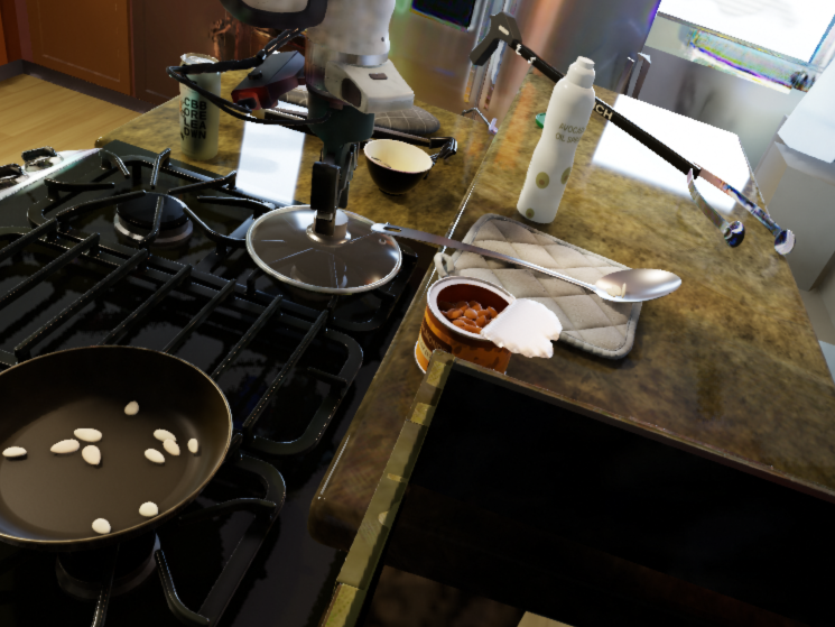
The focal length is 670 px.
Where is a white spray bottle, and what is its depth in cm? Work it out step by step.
Location: (557, 130)
Edges: (532, 220), (586, 58)
Span in the image = sqrt((586 - 532)^2 + (220 - 58)^2) = 171 px
Real span: about 20.4 cm
Depth = focal length * real span / span in the image = 670 * 20.4 / 171 = 79.9 cm
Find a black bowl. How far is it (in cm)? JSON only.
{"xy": [404, 167], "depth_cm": 119.9}
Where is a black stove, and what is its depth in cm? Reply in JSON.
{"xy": [56, 187], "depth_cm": 84.1}
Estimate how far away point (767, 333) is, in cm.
80.8
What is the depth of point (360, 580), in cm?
29.4
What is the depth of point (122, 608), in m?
0.53
